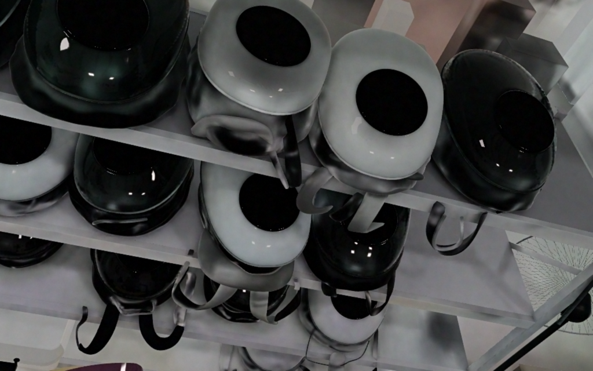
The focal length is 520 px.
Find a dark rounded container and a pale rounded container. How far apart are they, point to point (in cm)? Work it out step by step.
Dark rounded container: pixel (507, 127), depth ≈ 129.4 cm
Pale rounded container: pixel (246, 94), depth ≈ 111.5 cm
Offset in the image plane ≈ 63.5 cm
Depth offset = 129.4 - 111.5 = 17.9 cm
Straight-line distance = sqrt(offset in the image plane^2 + depth offset^2) = sqrt(63.5^2 + 17.9^2) = 66.0 cm
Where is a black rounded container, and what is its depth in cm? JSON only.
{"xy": [137, 290], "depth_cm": 172.2}
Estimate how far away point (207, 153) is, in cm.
122.2
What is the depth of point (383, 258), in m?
1.539
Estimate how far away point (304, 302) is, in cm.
194.0
